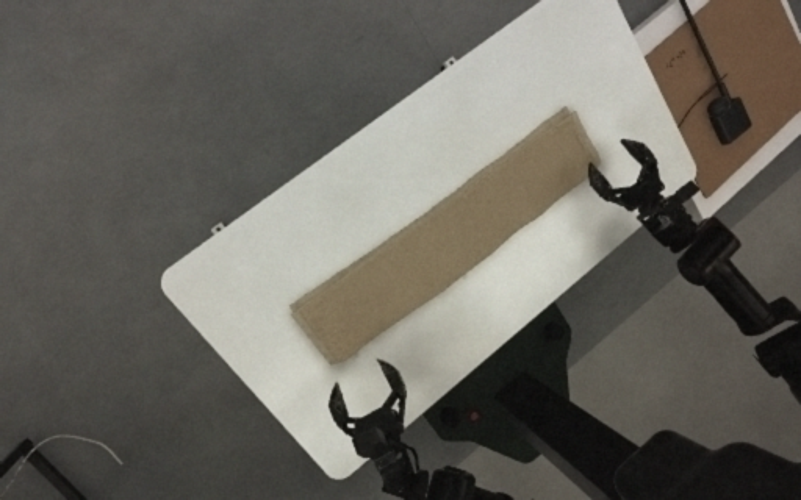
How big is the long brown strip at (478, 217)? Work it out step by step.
Actual size ~ 78.8 cm
Edges: (309, 339), (589, 137)
Size in pixels = sqrt((589 - 309)**2 + (339 - 137)**2) = 345 px
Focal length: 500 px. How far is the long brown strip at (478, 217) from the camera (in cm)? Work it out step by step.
Depth = focal length * actual size / size in pixels = 500 * 78.8 / 345 = 114.2 cm
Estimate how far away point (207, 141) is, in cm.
167.9
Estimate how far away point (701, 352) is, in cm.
239.5
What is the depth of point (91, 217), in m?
1.607
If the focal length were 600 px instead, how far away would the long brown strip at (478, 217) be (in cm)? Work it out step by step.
Depth = focal length * actual size / size in pixels = 600 * 78.8 / 345 = 137.0 cm
